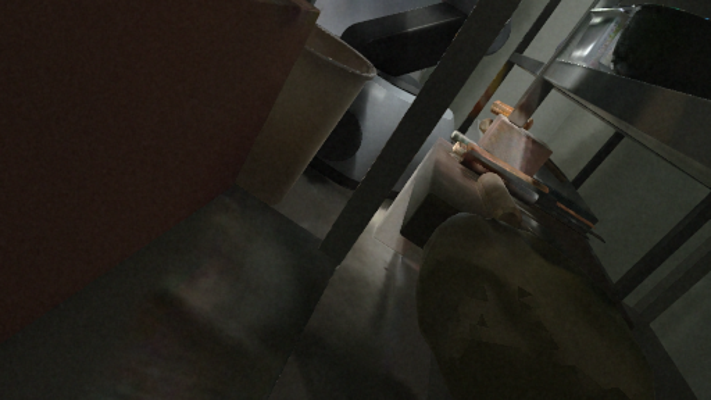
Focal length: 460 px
Q: Is the spot at pixel <681, 18> less than 0.2 m from the camera? (yes/no)
A: no
Q: Work out whether the spot at pixel <500, 329> or the spot at pixel <485, 184> is the more distant one.
A: the spot at pixel <485, 184>
Q: How far is the spot at pixel <556, 228> from me, looking through this camera? No need to be exact.
A: 0.92 m
